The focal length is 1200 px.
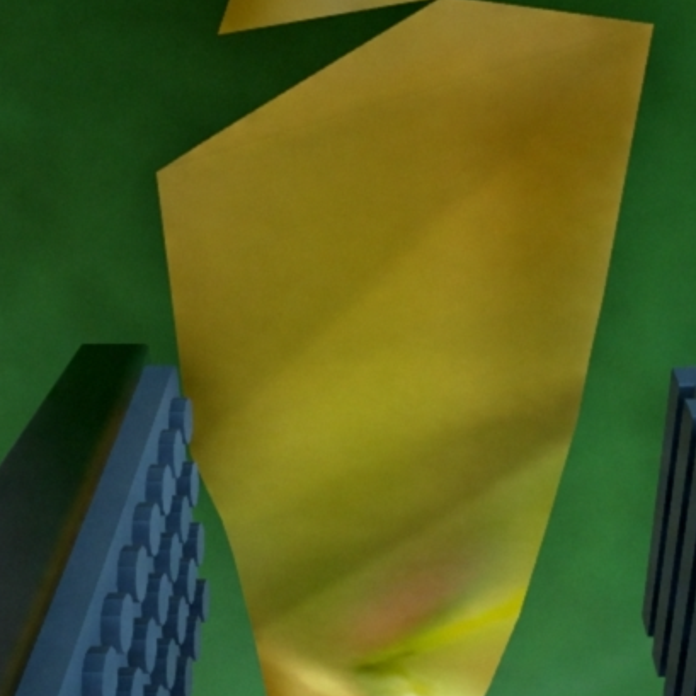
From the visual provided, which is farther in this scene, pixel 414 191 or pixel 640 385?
pixel 640 385

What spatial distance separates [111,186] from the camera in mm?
106

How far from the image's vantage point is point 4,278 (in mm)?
115

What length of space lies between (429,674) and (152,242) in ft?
0.17

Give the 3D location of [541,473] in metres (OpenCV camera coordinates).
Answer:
(0.015, 0.010, 0.095)

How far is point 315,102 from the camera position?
0.06 m

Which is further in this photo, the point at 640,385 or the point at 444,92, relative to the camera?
the point at 640,385

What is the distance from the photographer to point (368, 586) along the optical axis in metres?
0.11

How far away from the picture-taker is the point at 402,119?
0.211 ft

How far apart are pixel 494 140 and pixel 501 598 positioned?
0.06m

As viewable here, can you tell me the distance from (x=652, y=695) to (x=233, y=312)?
0.357ft

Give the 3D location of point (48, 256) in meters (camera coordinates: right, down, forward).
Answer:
(-0.028, -0.008, 0.113)

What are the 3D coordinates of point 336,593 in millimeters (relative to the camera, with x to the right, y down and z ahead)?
(-1, 23, 111)

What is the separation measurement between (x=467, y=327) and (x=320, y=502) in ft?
0.09

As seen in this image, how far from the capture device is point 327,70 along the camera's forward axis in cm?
6.1

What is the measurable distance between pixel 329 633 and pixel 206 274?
0.05m

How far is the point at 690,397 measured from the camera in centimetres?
7.9

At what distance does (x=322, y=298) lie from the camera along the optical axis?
7.7 cm

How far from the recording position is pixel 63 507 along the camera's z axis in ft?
0.22
